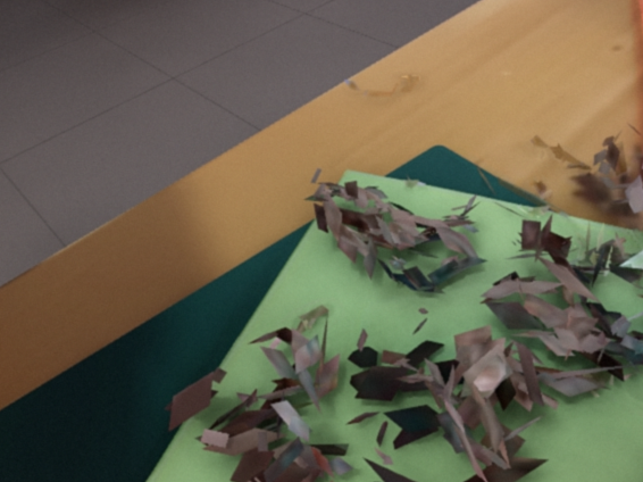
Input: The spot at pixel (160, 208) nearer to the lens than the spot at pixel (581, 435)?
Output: no
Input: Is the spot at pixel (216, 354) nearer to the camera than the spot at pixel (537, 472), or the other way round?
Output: the spot at pixel (537, 472)
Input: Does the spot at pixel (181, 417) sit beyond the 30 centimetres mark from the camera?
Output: no
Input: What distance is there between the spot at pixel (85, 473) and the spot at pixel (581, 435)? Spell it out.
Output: twelve centimetres
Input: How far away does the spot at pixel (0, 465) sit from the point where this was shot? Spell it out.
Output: fourteen centimetres
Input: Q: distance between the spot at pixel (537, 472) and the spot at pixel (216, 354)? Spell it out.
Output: nine centimetres
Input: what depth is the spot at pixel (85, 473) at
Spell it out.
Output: fourteen centimetres
